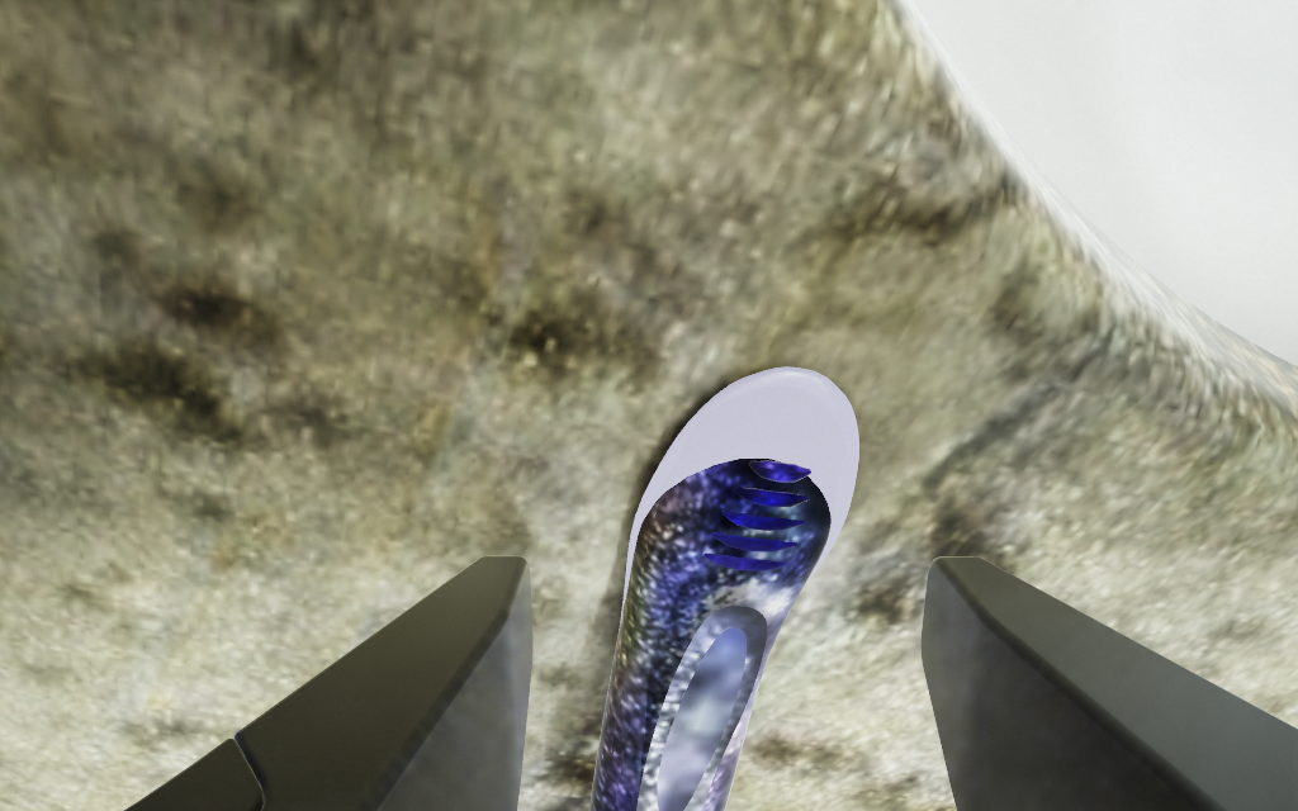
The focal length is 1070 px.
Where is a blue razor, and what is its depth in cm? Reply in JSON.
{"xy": [710, 582], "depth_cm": 9.7}
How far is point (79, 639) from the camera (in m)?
0.111
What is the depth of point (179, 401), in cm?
8.9
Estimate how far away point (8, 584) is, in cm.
10.5
